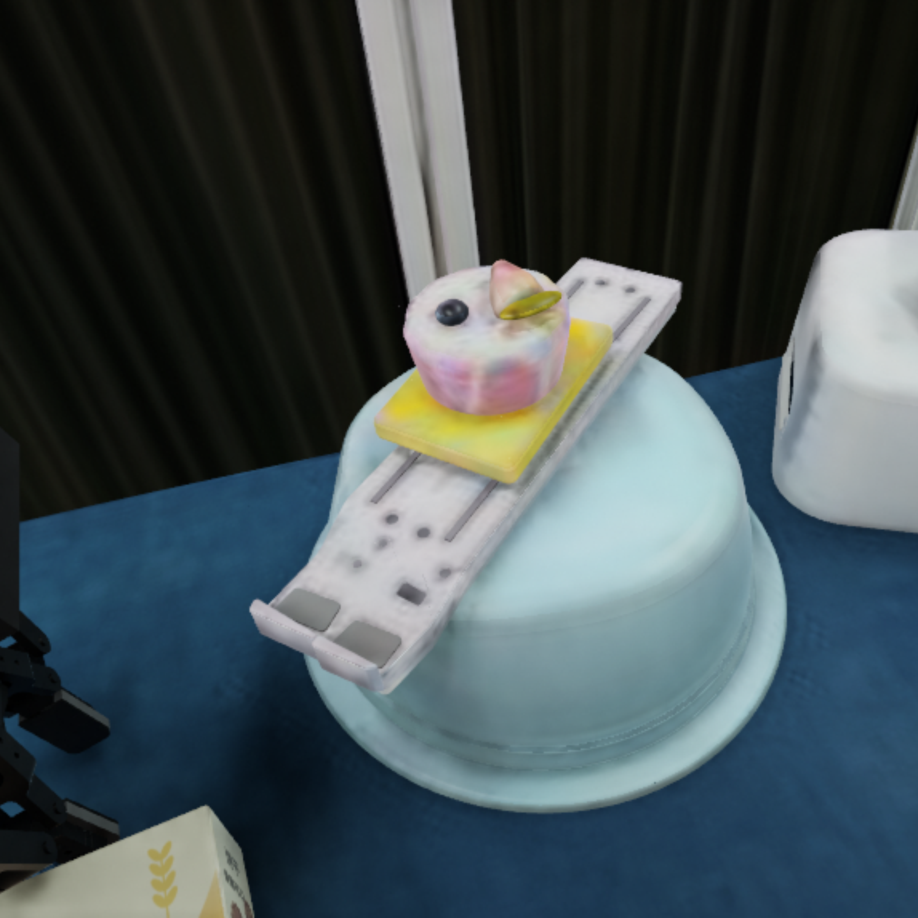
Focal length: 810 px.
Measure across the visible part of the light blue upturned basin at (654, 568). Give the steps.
Real size ≈ 19.1 cm
Edges: (419, 784), (745, 496)
Size in pixels = sqrt((745 - 419)^2 + (784 - 496)^2) = 435 px
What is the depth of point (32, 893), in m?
0.31
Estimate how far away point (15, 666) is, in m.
0.33
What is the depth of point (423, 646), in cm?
29.2
